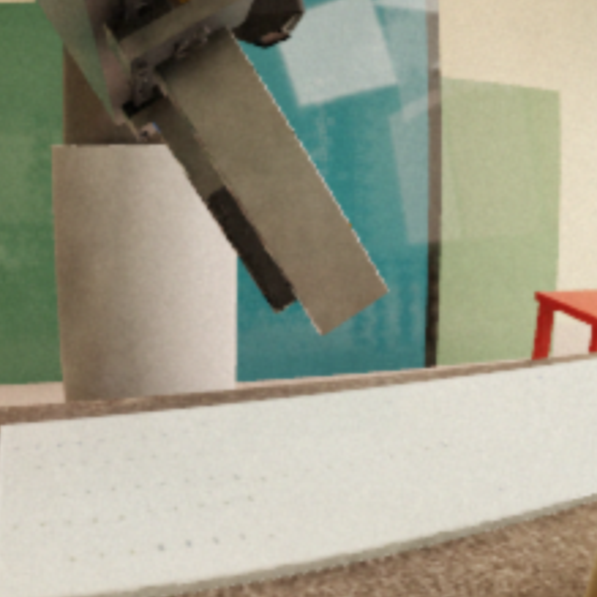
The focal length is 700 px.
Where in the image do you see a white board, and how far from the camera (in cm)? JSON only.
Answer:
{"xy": [445, 470], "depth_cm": 29.3}

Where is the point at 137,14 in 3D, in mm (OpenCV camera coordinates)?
(-40, -72, 165)

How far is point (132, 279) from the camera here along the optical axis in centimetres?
52.7

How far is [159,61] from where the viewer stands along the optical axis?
180mm

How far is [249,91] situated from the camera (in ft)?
0.618

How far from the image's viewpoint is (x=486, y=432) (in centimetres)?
33.2

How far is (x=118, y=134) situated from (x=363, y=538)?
0.377m

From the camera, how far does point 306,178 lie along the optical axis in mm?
195

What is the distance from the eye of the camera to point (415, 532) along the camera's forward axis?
0.801 ft

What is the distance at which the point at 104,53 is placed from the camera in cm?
19.0

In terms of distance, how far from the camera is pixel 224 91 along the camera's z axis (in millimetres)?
187

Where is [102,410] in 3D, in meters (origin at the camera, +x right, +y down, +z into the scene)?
(-0.103, 0.058, 0.355)

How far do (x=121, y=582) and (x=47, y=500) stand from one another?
6.3 centimetres
